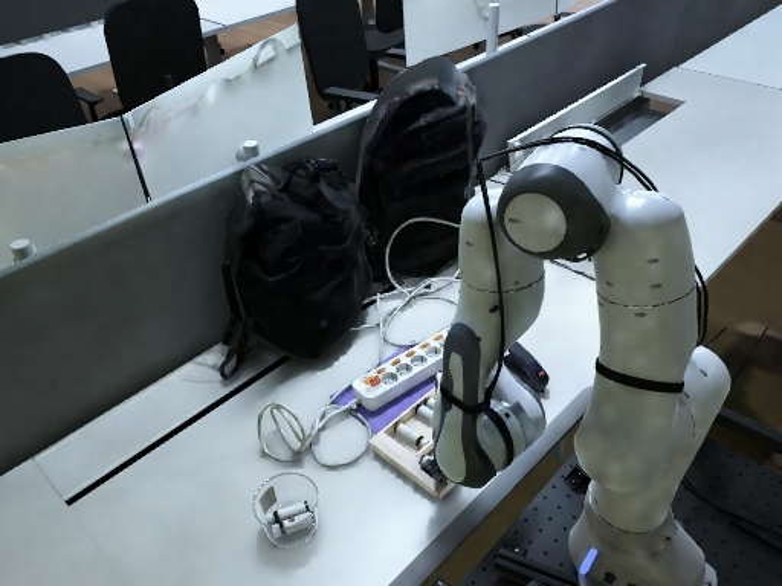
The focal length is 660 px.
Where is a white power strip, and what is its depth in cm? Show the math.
Location: (399, 377)
Edge pixels: (394, 357), (411, 387)
Size in pixels = sqrt((411 - 394)^2 + (387 - 357)^2) = 34 px
True size: about 7.9 cm
Distance from the camera = focal length * true size / size in pixels = 660 * 7.9 / 34 = 153.4 cm
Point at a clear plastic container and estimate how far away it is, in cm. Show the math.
Location: (289, 486)
Edge pixels: (285, 473), (285, 545)
Size in pixels = 545 - 473 = 72 px
True size: about 12.6 cm
Distance from the camera = focal length * true size / size in pixels = 660 * 12.6 / 72 = 115.5 cm
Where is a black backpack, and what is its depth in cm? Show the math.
Location: (275, 214)
Edge pixels: (295, 358), (298, 160)
Size in pixels = sqrt((298 - 295)^2 + (358 - 160)^2) = 198 px
True size: about 44.9 cm
Distance from the camera = focal length * true size / size in pixels = 660 * 44.9 / 198 = 149.7 cm
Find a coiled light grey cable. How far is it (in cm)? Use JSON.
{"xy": [303, 443], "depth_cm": 131.0}
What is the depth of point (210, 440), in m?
1.383
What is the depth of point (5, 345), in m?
1.245
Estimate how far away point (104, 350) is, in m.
1.407
